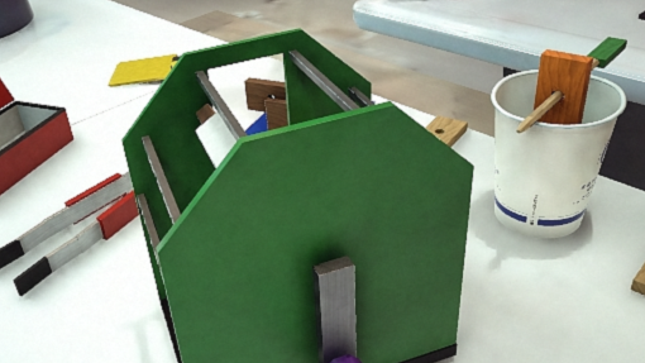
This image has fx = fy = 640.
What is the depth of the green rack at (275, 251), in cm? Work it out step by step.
True size ~ 13.9 cm
Edges: (154, 280), (470, 205)
Size in pixels = sqrt((470 - 154)**2 + (280 - 205)**2) = 325 px
Distance = focal length * true size / size in pixels = 640 * 13.9 / 325 = 27.4 cm
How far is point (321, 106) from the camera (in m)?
0.34
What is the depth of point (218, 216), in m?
0.24
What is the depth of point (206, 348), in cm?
27.5
